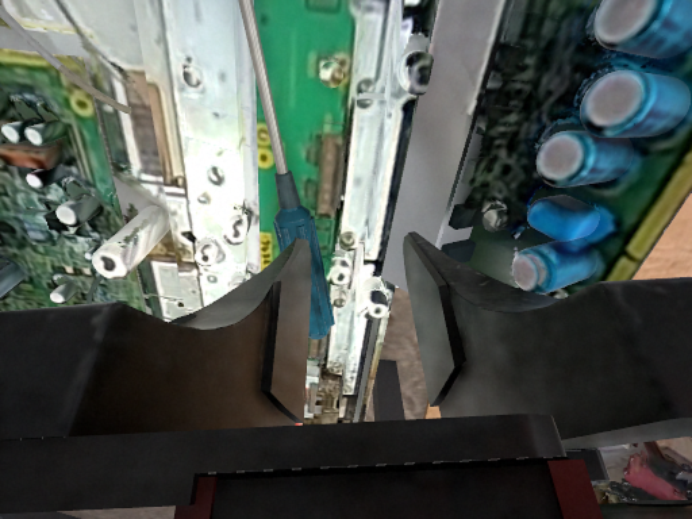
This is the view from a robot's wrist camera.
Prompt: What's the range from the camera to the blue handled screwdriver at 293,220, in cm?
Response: Approx. 18 centimetres

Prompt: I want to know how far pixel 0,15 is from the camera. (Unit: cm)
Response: Approx. 13 centimetres

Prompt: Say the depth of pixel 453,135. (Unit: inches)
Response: Approx. 5 inches

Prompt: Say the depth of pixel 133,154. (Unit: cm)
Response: Approx. 19 centimetres

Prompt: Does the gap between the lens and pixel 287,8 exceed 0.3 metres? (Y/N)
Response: N

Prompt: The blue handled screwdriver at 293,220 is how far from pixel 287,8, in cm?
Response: Approx. 9 centimetres

